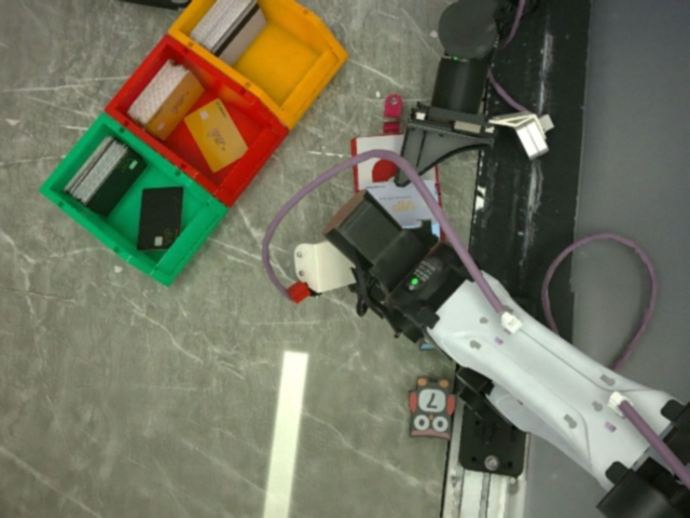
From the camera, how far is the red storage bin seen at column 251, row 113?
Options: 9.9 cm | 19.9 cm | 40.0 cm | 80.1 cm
80.1 cm
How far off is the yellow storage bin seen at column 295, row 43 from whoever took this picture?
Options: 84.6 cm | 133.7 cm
84.6 cm
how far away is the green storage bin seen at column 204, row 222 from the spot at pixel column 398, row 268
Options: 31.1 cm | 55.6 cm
31.1 cm
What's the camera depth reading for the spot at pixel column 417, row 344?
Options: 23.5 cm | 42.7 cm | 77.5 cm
77.5 cm
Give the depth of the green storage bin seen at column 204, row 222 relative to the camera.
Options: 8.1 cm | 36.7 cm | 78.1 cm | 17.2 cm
78.1 cm
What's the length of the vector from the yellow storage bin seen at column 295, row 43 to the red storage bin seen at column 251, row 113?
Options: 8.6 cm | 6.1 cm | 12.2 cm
12.2 cm
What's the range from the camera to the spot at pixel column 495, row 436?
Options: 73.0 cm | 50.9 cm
73.0 cm
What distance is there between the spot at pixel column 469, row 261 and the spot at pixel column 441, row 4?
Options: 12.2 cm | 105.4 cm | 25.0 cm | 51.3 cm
51.3 cm
